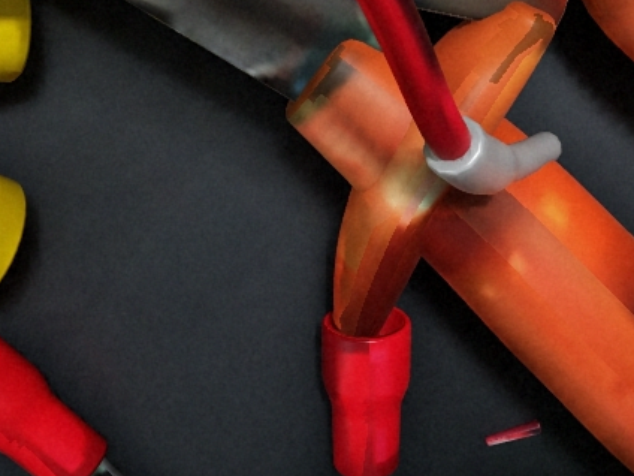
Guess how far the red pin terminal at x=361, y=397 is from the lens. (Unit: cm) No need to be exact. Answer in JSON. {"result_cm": 11}
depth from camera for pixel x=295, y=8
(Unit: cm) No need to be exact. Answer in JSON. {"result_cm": 9}
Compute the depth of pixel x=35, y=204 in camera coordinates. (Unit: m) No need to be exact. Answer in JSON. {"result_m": 0.12}
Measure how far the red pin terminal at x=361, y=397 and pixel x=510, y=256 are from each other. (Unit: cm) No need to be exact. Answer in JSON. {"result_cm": 3}
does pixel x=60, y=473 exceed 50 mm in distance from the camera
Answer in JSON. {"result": true}
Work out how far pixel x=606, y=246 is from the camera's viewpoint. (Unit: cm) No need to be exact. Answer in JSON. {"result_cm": 10}
